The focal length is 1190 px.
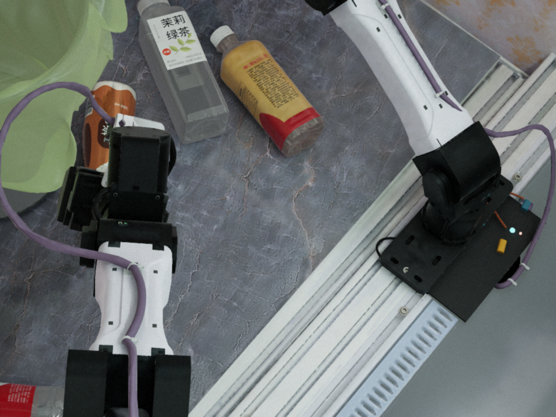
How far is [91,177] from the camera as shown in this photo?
3.940 feet

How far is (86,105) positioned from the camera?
1468mm

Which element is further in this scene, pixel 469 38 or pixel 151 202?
pixel 469 38

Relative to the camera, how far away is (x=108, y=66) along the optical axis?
1499 millimetres

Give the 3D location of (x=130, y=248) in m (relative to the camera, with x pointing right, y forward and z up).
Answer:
(-0.126, 1.013, -0.035)

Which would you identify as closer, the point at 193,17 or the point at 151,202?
the point at 151,202

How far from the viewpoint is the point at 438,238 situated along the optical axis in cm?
143.0

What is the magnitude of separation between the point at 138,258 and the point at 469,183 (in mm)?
479

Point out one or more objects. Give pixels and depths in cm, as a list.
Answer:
- clear plastic bottle (178, 92): 143.0 cm

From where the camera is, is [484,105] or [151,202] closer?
[151,202]

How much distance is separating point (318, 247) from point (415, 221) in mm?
124

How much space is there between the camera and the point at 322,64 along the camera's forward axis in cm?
154.8

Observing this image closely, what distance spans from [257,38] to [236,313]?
0.391m

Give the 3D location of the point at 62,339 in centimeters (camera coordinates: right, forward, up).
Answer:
(-23.9, 132.0, -14.6)

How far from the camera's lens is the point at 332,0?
1308 mm

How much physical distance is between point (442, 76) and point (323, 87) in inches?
6.42

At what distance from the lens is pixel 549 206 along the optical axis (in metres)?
1.438

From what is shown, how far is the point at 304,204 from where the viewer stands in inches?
56.93
